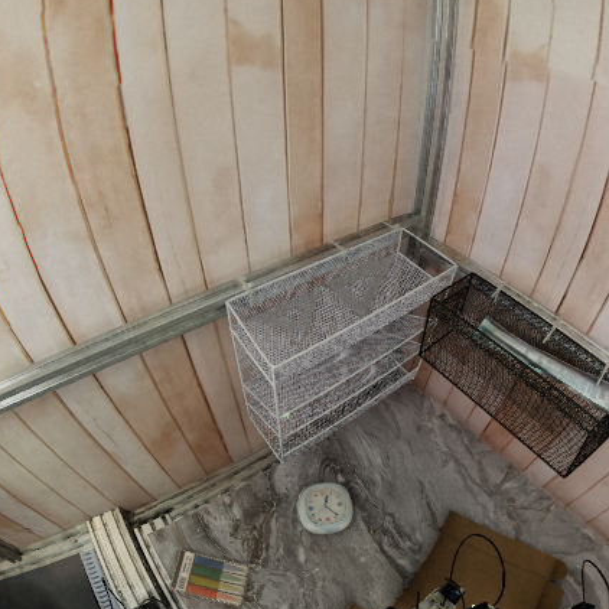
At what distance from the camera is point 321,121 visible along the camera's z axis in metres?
0.421

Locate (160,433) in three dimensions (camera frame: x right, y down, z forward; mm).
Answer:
(-251, 229, 573)

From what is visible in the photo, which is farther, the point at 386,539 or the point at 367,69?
the point at 386,539

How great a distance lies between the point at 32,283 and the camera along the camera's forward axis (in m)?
0.321

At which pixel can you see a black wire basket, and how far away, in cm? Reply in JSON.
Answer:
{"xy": [550, 399], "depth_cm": 39.2}

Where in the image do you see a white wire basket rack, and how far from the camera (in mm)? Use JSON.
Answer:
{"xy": [347, 352], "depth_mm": 572}

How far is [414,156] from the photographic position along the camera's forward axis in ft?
1.777

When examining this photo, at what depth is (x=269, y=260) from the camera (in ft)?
1.657

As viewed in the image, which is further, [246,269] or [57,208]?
[246,269]

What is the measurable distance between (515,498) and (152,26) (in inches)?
38.03

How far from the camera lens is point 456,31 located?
0.392 meters

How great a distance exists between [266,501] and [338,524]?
154 millimetres

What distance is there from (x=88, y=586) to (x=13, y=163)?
73.9 centimetres

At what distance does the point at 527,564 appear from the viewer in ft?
1.569

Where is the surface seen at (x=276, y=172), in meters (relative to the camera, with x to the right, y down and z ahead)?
(-0.036, -0.165, 0.431)

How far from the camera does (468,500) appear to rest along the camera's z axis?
613 mm

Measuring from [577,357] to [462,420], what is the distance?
1.290 feet

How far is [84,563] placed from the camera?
502 mm
